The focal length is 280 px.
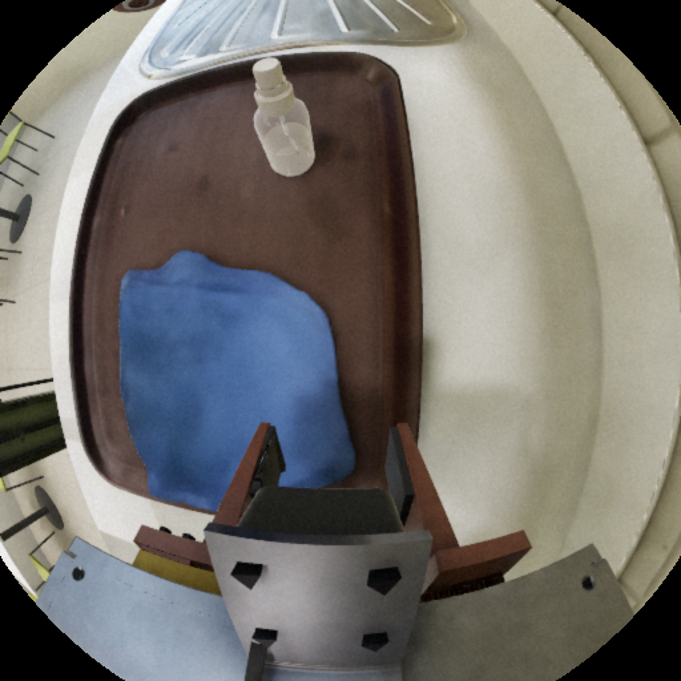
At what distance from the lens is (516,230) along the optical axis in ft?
0.615

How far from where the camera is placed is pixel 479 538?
197 millimetres

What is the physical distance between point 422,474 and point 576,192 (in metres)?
0.313

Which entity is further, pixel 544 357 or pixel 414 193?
pixel 544 357

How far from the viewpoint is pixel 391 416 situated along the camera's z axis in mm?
182

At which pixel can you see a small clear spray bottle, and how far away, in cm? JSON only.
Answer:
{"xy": [275, 135], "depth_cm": 12.9}

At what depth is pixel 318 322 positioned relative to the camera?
0.589 feet

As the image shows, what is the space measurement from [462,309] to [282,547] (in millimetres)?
196

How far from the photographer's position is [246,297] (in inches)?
7.05

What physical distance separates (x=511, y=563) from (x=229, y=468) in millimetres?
191

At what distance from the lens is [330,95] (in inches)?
7.08

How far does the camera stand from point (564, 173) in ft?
0.605

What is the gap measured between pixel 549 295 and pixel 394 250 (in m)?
0.146

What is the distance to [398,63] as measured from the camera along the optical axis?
0.594 feet

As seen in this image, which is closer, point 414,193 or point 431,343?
point 414,193

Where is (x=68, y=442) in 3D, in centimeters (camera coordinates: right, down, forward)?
(-31.5, 11.8, 19.5)

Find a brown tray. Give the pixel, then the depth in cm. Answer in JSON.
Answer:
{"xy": [194, 170], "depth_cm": 18.2}

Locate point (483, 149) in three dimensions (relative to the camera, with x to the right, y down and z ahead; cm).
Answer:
(12.8, -17.1, 18.5)
